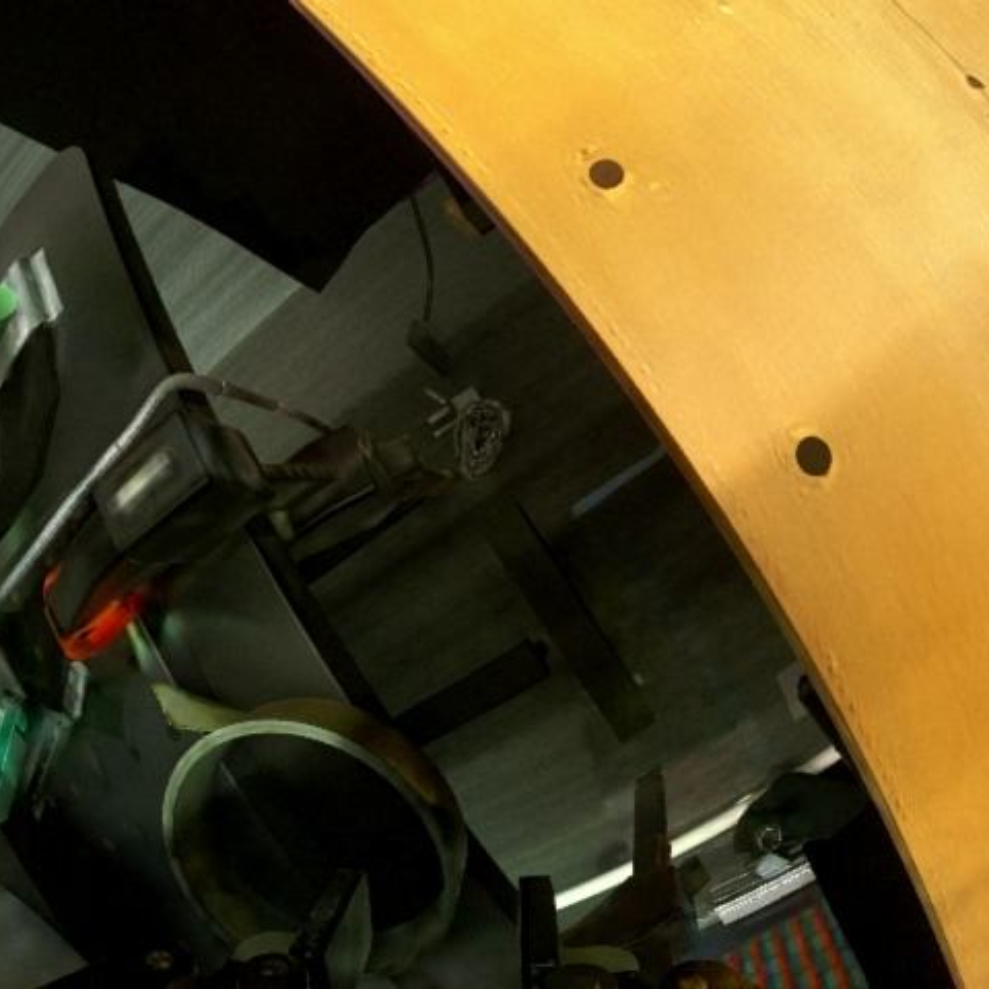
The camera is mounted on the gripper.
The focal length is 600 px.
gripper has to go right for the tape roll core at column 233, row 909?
No.
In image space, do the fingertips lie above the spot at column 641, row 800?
No.
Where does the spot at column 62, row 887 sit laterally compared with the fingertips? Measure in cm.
Left 15 centimetres.
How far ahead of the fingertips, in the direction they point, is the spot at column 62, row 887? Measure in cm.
4 centimetres.
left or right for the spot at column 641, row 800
Right.
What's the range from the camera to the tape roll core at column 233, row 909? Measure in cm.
14 centimetres.
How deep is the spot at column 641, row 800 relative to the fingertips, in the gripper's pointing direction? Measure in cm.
21 centimetres.
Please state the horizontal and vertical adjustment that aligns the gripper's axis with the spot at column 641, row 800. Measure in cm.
Right 10 centimetres and down 6 centimetres.
